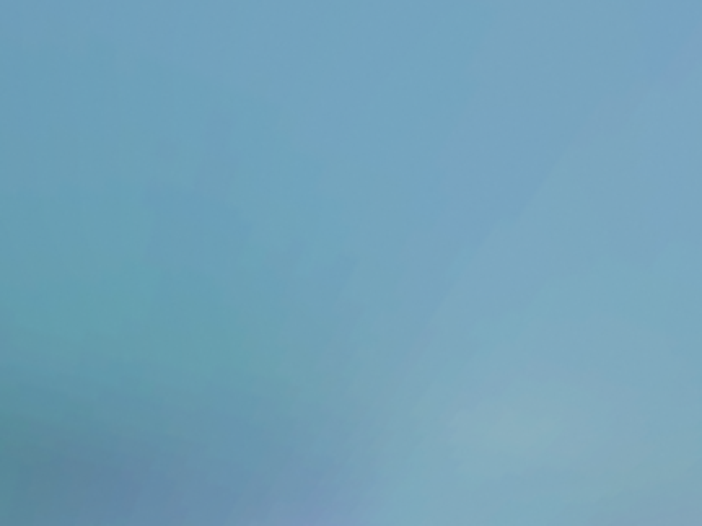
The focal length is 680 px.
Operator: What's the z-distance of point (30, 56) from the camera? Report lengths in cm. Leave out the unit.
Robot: 21.6
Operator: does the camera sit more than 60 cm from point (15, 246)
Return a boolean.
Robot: false
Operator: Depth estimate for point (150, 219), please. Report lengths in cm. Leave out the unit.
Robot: 25.5
